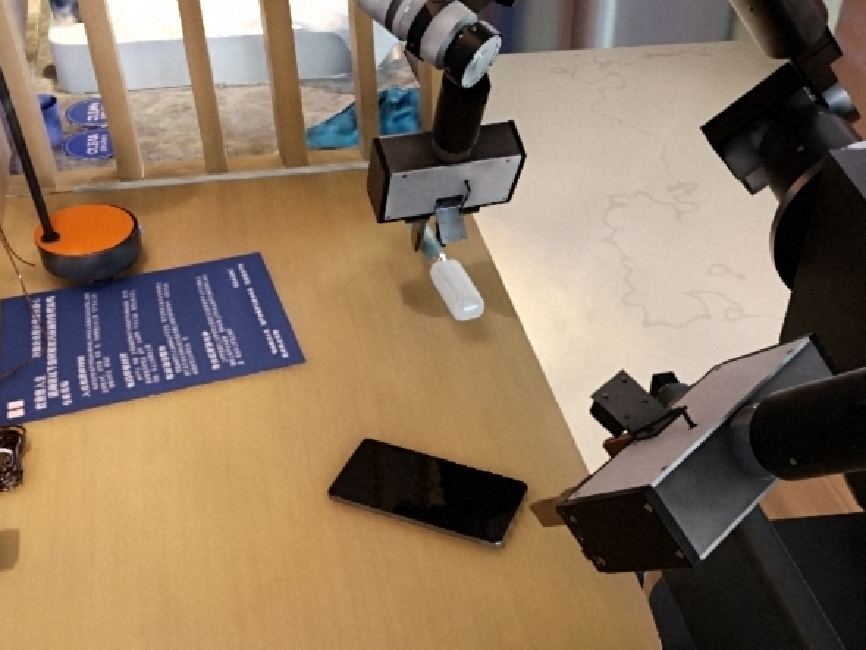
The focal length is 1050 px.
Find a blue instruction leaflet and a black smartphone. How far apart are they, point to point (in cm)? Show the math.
Blue instruction leaflet: pixel (141, 316), depth ≈ 108.5 cm
Black smartphone: pixel (468, 518), depth ≈ 89.5 cm
Difference in the image plane ≈ 40.2 cm
Depth difference = 108.5 − 89.5 = 19.0 cm
Distance = √(difference in the image plane² + depth difference²) = √(40.2² + 19.0²) = 44.5 cm
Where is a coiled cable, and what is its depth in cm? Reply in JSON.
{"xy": [12, 435], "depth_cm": 93.3}
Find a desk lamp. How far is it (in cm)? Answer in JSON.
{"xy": [84, 254], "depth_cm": 108.9}
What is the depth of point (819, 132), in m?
1.20
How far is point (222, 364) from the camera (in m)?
1.04
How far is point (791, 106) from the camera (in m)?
1.28
